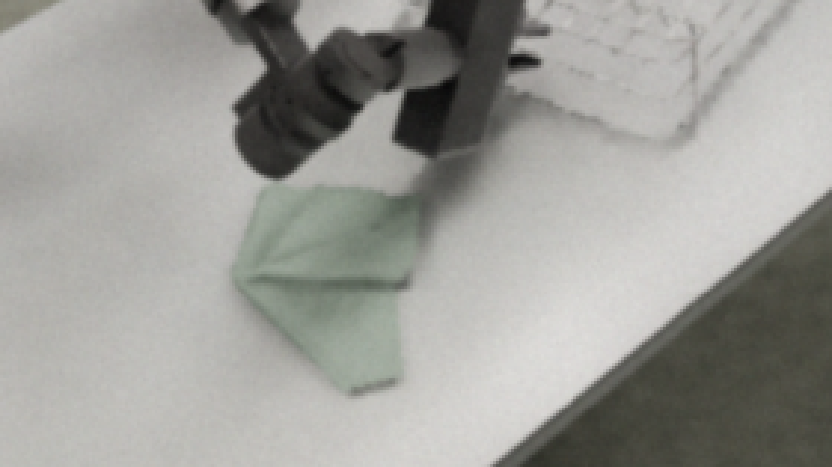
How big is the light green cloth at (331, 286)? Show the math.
Actual size ~ 13.4 cm
Edge pixels: (232, 276), (397, 293)
Size in the image = sqrt((397 - 232)**2 + (293 - 276)**2) = 166 px
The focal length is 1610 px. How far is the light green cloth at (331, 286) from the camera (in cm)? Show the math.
Depth = focal length * actual size / size in the image = 1610 * 13.4 / 166 = 130.0 cm
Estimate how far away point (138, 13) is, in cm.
158.8
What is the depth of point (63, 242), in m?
1.358
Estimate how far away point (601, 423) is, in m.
2.132
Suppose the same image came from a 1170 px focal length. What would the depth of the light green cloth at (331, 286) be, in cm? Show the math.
Depth = focal length * actual size / size in the image = 1170 * 13.4 / 166 = 94.4 cm
